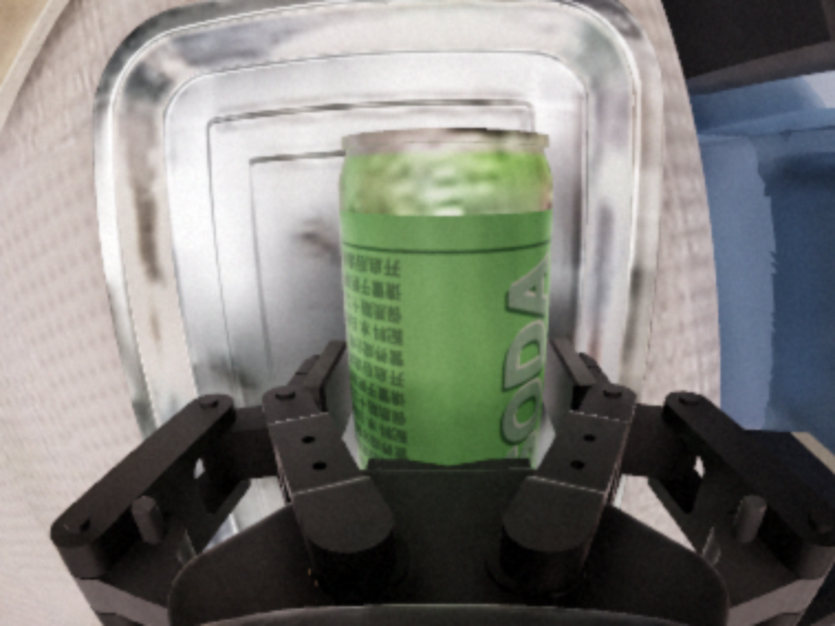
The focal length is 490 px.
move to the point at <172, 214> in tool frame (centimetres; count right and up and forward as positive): -10, 5, 1
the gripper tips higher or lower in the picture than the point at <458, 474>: higher
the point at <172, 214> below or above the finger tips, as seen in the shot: above
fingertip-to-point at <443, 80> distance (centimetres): 9
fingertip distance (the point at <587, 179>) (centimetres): 8
